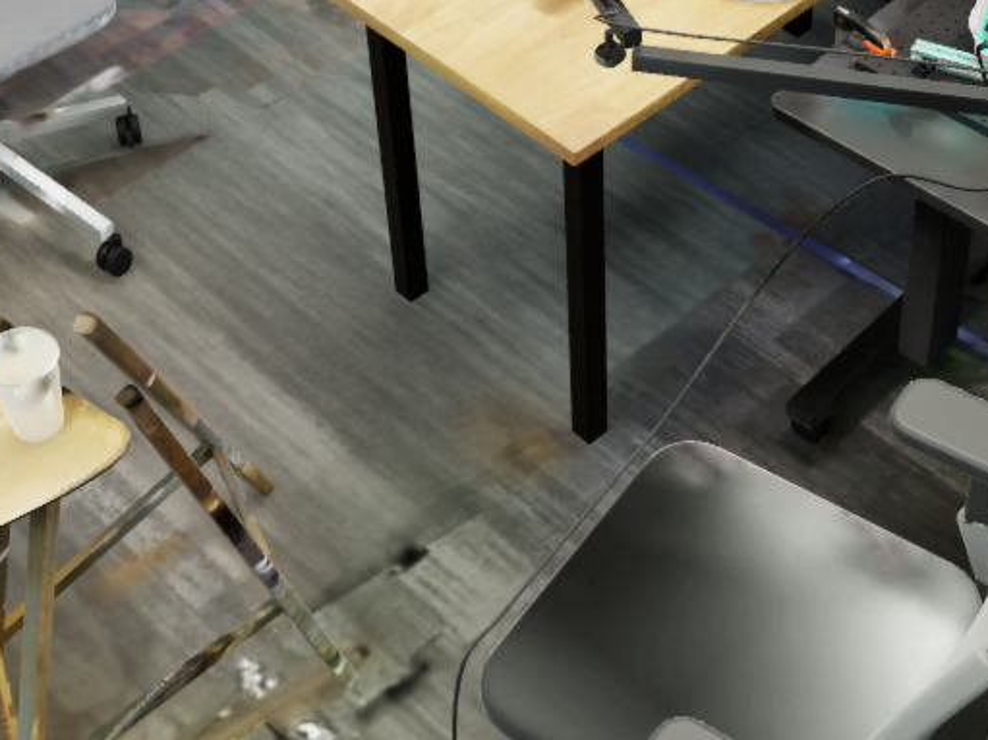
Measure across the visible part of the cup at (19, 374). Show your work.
Actual size ≈ 13.7 cm
Edge pixels: (17, 328), (24, 440)
Size in the image = sqrt((24 - 17)^2 + (440 - 328)^2) = 112 px
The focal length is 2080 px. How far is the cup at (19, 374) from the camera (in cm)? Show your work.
Distance = focal length * actual size / size in the image = 2080 * 13.7 / 112 = 254.4 cm
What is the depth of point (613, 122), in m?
2.933
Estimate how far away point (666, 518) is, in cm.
261.6
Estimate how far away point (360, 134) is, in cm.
403.4
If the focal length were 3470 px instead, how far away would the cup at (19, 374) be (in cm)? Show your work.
Distance = focal length * actual size / size in the image = 3470 * 13.7 / 112 = 424.5 cm
